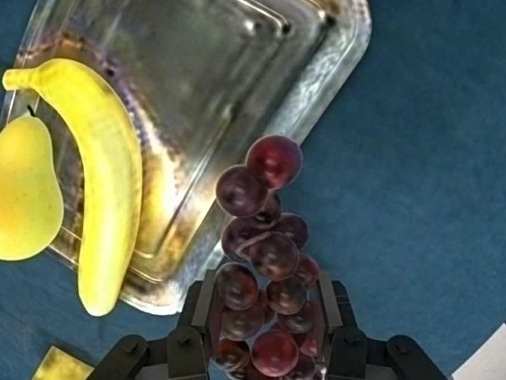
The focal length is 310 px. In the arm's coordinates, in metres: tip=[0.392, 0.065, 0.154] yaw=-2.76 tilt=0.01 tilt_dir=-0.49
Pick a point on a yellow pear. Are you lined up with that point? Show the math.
Yellow pear: at (8, 210)
Spot straight below the gripper: (268, 218)
Gap right in the image ≈ -0.140 m
Gap up in the image ≈ 0.038 m
Image right, in the arm's axes = (cos(yaw), sin(yaw)) = (cos(-2.76), sin(-2.76)) = (-0.928, -0.372)
Image up, in the arm's axes = (-sin(yaw), cos(yaw)) = (0.372, -0.928)
Move = gap right · image right + gap up · image up = -0.140 · (-0.928, -0.372) + 0.038 · (0.372, -0.928) = (0.144, 0.017) m
New position = tip + move = (0.392, 0.065) + (0.144, 0.017) = (0.536, 0.082) m
Distance to move = √(0.144² + 0.017²) = 0.145 m
Lined up (within 0.02 m)? 0.145 ≥ 0.02, so no
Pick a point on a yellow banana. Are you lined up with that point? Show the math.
Yellow banana: at (114, 172)
Spot straight below the gripper: (268, 218)
Gap right in the image ≈ -0.084 m
Gap up in the image ≈ 0.045 m
Image right, in the arm's axes = (cos(yaw), sin(yaw)) = (cos(-2.76), sin(-2.76)) = (-0.928, -0.372)
Image up, in the arm's axes = (-sin(yaw), cos(yaw)) = (0.372, -0.928)
Move = gap right · image right + gap up · image up = -0.084 · (-0.928, -0.372) + 0.045 · (0.372, -0.928) = (0.095, -0.011) m
New position = tip + move = (0.392, 0.065) + (0.095, -0.011) = (0.487, 0.054) m
Distance to move = √(0.095² + (-0.011)²) = 0.096 m
Lined up (within 0.02 m)? 0.096 ≥ 0.02, so no
